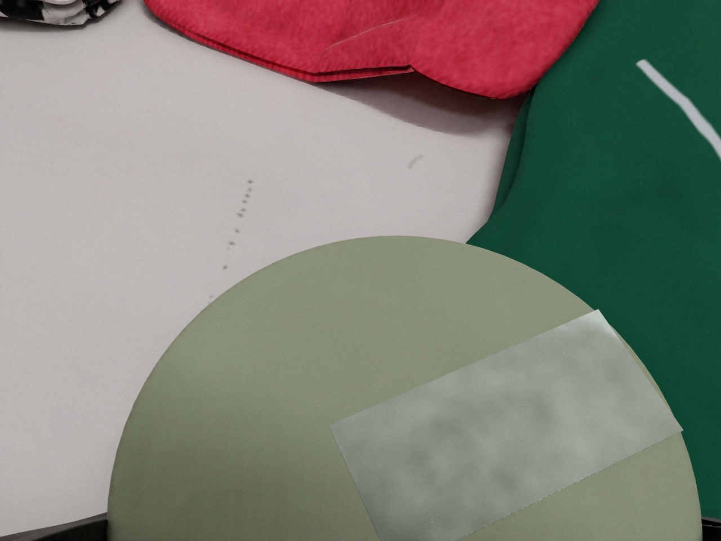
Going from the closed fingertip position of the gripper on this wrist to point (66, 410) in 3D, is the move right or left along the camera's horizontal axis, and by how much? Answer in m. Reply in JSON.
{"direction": "left", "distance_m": 0.083}

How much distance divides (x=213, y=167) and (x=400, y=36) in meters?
0.076

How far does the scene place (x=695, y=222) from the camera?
205mm

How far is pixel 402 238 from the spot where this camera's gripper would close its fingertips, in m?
0.039

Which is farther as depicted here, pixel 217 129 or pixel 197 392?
pixel 217 129

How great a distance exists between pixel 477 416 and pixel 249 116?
0.191m

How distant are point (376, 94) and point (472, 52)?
4.1cm

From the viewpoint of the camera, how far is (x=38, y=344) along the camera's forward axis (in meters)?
0.211

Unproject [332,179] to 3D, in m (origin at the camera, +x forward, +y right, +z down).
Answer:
(0.252, -0.009, -0.030)

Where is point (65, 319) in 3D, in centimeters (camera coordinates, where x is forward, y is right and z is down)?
(21.6, -8.4, 1.4)

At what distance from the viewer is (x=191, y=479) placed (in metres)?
0.097

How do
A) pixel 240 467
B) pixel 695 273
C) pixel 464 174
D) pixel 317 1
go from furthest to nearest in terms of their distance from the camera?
1. pixel 317 1
2. pixel 464 174
3. pixel 695 273
4. pixel 240 467

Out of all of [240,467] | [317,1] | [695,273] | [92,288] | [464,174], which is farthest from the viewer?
[317,1]

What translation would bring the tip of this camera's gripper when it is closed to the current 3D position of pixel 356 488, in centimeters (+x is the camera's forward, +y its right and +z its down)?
(-1.5, -0.6, -0.6)

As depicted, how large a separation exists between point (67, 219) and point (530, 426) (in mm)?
183

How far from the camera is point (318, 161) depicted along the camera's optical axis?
25.6 cm

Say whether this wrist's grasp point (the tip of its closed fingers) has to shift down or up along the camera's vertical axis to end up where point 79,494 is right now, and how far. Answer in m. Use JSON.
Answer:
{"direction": "down", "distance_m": 0.022}

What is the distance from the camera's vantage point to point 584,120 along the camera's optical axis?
232mm

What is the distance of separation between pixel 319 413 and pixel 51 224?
6.56 inches

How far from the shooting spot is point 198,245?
0.766ft

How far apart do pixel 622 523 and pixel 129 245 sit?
0.177m

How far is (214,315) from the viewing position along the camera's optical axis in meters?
0.109

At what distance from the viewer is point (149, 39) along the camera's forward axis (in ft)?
0.956

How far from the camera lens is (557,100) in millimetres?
239

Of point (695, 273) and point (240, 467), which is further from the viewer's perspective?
point (695, 273)

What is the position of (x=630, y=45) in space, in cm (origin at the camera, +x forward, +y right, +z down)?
(25.1, 9.0, -7.5)

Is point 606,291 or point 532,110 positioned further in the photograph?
point 532,110
